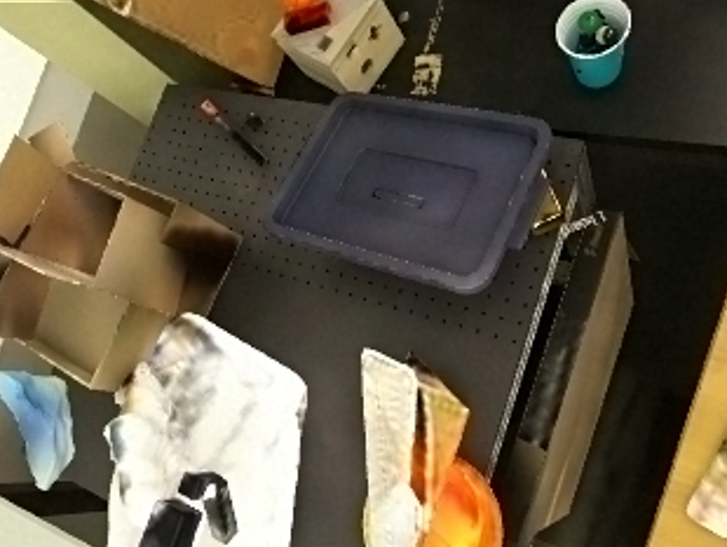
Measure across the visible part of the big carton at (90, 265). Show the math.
Real span ≈ 29.8 cm
Edge pixels: (46, 359), (131, 181)
Span in pixels = sqrt((131 - 46)^2 + (359 - 181)^2) = 197 px
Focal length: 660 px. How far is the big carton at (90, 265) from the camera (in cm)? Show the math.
Distance from the camera = focal length * real span / span in pixels = 660 * 29.8 / 197 = 99.8 cm
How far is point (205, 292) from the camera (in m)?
1.038
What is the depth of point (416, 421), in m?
0.828
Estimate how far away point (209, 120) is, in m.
1.172
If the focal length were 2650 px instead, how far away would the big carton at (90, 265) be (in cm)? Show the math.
Distance from the camera = focal length * real span / span in pixels = 2650 * 29.8 / 197 = 400.9 cm
